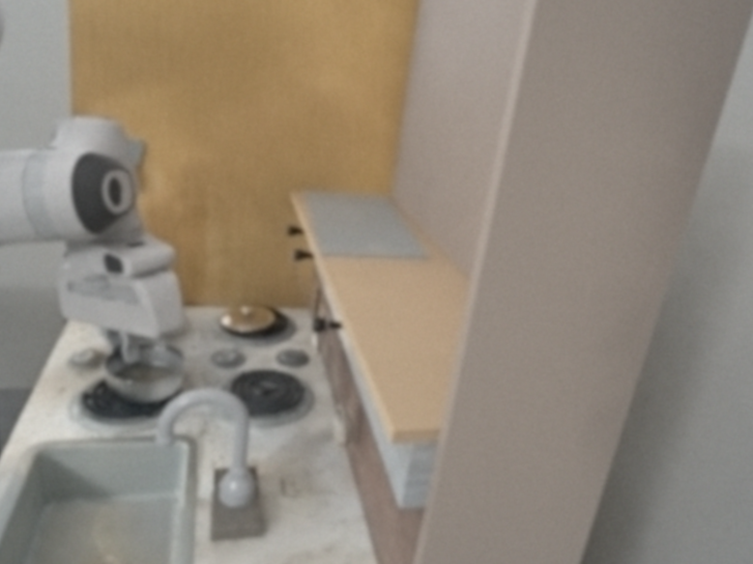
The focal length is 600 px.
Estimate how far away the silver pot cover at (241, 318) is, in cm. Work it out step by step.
Real span ≈ 8.2 cm
Opposite edges: (221, 318), (274, 318)
Span in the image = 274 - 221 = 53 px
Distance from the camera = focal length × real span / span in the image = 600 × 8.2 / 53 = 92.8 cm
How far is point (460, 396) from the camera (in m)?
0.402
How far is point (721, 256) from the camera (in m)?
1.053
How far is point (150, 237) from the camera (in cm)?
72.5
